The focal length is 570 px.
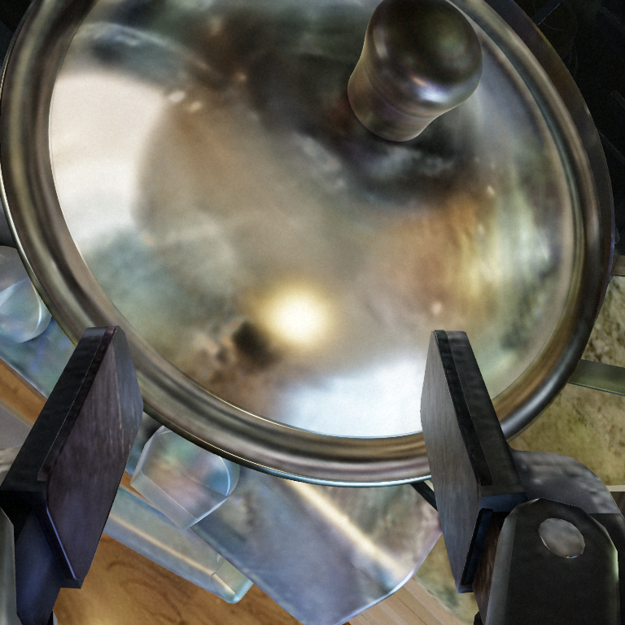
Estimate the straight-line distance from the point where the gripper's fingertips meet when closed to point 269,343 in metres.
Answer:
0.080

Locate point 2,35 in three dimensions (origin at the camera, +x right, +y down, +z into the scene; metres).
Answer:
(-0.156, -0.140, 0.289)

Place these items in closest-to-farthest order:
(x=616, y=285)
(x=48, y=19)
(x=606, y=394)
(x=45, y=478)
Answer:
(x=45, y=478) → (x=48, y=19) → (x=606, y=394) → (x=616, y=285)

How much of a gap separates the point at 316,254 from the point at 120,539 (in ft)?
0.797

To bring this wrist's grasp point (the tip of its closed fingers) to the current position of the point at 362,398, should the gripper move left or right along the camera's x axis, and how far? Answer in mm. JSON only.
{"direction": "right", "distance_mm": 24}

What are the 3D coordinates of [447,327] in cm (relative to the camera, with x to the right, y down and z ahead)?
(4.9, 0.5, 20.7)

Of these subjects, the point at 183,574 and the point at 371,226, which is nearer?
the point at 371,226

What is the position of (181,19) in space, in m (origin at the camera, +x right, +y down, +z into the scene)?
(-0.047, -0.105, 0.204)

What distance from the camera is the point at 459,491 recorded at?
82 millimetres

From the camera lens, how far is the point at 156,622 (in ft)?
3.537

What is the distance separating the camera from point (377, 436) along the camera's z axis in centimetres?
21.1

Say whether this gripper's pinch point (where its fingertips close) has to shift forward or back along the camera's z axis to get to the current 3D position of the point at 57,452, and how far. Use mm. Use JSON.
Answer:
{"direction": "back", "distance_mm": 34}

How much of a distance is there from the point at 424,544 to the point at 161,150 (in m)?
0.234

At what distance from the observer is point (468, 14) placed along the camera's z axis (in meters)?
0.296

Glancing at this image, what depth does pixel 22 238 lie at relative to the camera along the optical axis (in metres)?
0.185

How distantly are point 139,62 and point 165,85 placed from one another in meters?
0.015

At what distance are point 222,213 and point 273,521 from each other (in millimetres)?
179

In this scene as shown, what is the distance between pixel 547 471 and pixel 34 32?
0.225m

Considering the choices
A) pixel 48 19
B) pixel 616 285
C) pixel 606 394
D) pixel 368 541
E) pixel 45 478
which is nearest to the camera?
pixel 45 478

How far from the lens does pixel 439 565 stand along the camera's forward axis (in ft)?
1.045

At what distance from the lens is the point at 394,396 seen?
0.675ft

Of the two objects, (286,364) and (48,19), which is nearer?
(286,364)

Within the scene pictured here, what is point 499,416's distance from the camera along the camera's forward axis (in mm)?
232

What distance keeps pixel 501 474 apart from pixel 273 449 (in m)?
0.131

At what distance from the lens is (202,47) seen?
0.649 ft

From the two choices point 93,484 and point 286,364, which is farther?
point 286,364

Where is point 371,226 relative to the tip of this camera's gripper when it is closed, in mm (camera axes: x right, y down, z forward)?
(26, -38, 82)
